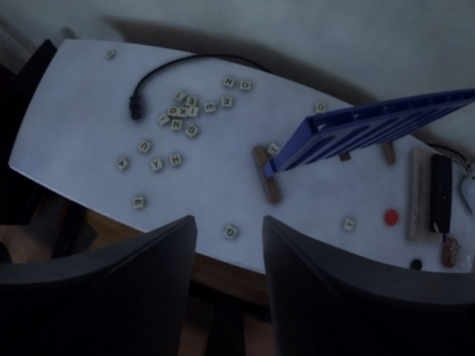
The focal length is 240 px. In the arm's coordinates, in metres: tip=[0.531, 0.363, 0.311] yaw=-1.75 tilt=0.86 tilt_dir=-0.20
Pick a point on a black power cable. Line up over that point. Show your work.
Black power cable: at (136, 114)
Going straight down, the gripper lands at: (232, 213)
Error right in the image ≈ -0.174 m
Error up in the image ≈ 0.178 m
Image right, in the arm's axes = (cos(yaw), sin(yaw)) = (cos(-1.75), sin(-1.75)) = (-0.178, -0.984)
Image up, in the arm's axes = (-sin(yaw), cos(yaw)) = (0.984, -0.178)
Move = error right * image right + error up * image up = -0.174 * (-0.178, -0.984) + 0.178 * (0.984, -0.178) = (0.206, 0.140) m
Target = tip + move = (0.531, 0.363) + (0.206, 0.140) = (0.737, 0.503) m
Length of the move = sqrt(0.206^2 + 0.140^2) = 0.249 m
Lined up before moving (within 0.02 m)? 0.249 >= 0.02, so no
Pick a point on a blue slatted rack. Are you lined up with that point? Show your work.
Blue slatted rack: at (411, 109)
Going straight down, the gripper lands at: (232, 213)
Error right in the image ≈ 0.164 m
Error up in the image ≈ 0.093 m
Image right, in the arm's axes = (cos(yaw), sin(yaw)) = (cos(-1.75), sin(-1.75)) = (-0.178, -0.984)
Image up, in the arm's axes = (-sin(yaw), cos(yaw)) = (0.984, -0.178)
Move = error right * image right + error up * image up = 0.164 * (-0.178, -0.984) + 0.093 * (0.984, -0.178) = (0.062, -0.178) m
Target = tip + move = (0.531, 0.363) + (0.062, -0.178) = (0.593, 0.185) m
Length of the move = sqrt(0.062^2 + (-0.178)^2) = 0.188 m
Lined up (within 0.02 m)? 0.188 >= 0.02, so no
